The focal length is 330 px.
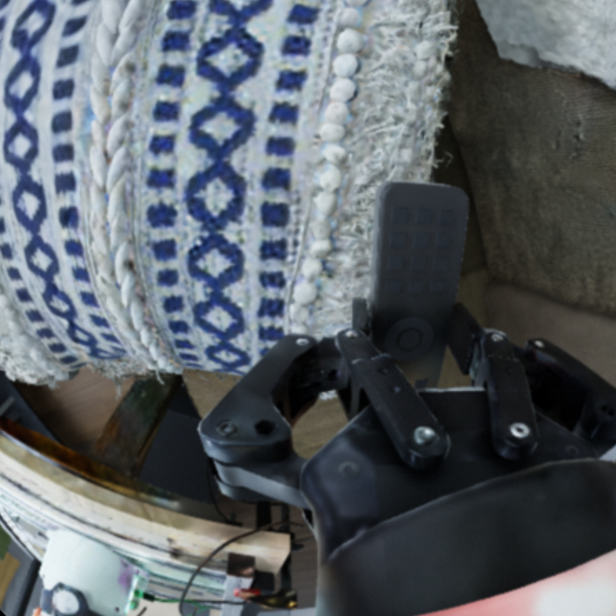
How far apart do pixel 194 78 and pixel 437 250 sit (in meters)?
0.164

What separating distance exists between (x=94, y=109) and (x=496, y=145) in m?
0.432

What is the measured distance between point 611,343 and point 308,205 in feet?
1.298

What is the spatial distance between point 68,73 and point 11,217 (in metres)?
0.112

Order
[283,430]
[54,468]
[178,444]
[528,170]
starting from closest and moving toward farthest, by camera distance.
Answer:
[283,430] < [528,170] < [54,468] < [178,444]

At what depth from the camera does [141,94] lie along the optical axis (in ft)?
0.476

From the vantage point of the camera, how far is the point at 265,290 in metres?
0.214

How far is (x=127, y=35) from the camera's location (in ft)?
0.388

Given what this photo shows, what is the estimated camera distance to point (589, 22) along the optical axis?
0.388 ft

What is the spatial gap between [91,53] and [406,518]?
24.5 centimetres

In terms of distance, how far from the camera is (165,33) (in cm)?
12.8

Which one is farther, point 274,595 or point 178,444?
point 178,444

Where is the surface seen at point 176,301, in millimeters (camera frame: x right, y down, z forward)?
(-93, -4, 217)

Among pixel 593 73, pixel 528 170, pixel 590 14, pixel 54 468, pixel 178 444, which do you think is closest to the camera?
pixel 590 14

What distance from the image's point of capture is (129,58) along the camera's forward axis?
12.8 centimetres

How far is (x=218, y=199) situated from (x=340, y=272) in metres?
0.092

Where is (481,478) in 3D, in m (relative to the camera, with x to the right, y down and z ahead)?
(0.038, 0.040, 0.060)

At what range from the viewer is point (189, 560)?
0.341 m

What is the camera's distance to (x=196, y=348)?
0.819 ft

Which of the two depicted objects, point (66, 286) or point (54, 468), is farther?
point (54, 468)

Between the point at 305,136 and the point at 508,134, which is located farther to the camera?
the point at 508,134

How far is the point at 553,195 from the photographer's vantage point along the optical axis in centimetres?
28.7

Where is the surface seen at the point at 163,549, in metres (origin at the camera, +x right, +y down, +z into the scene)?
(-0.219, 0.340, 0.350)
